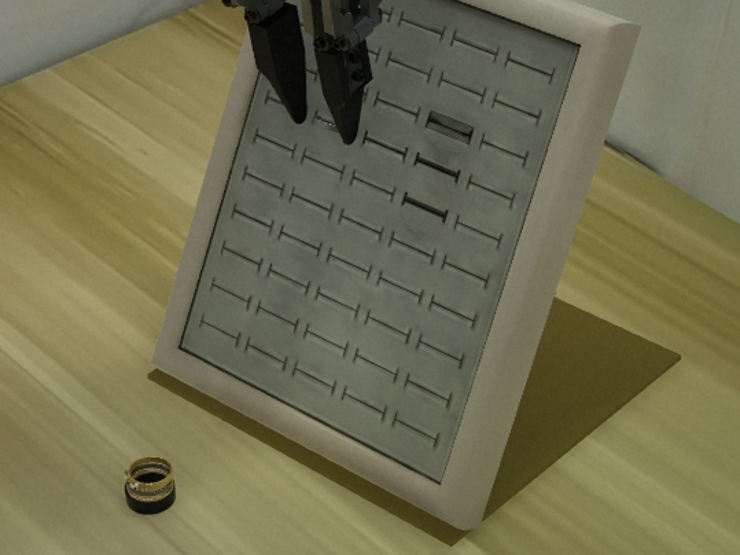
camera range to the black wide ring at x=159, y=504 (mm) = 1044
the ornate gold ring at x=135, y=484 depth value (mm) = 1039
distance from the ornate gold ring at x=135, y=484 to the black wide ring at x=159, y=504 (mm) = 15
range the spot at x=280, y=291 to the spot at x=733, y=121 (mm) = 272
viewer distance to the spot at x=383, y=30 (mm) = 1044
